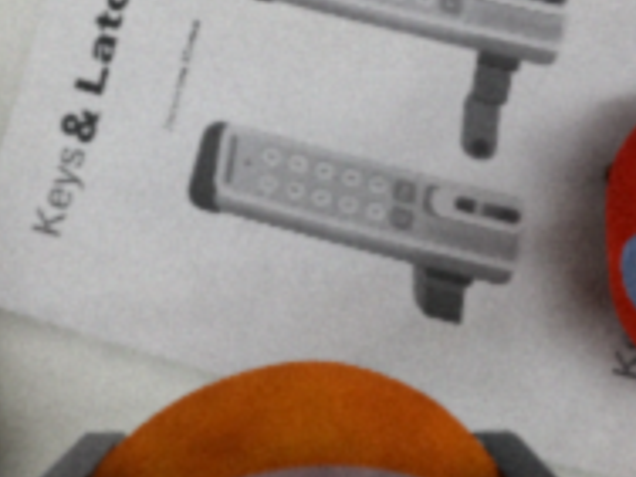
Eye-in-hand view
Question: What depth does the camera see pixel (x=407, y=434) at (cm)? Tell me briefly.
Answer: The range from the camera to pixel (x=407, y=434) is 8.4 centimeters.

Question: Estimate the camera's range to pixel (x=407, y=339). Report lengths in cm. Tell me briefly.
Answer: Pixel (x=407, y=339) sits 20.4 centimeters from the camera.

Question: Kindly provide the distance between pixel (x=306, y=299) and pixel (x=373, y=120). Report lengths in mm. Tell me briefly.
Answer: Straight-line distance, pixel (x=306, y=299) to pixel (x=373, y=120): 54 millimeters.

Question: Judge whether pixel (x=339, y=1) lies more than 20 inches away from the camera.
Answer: Nope

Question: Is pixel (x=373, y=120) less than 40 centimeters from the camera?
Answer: Yep

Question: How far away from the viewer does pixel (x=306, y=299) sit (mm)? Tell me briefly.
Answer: The estimated depth of pixel (x=306, y=299) from the camera is 206 millimeters.

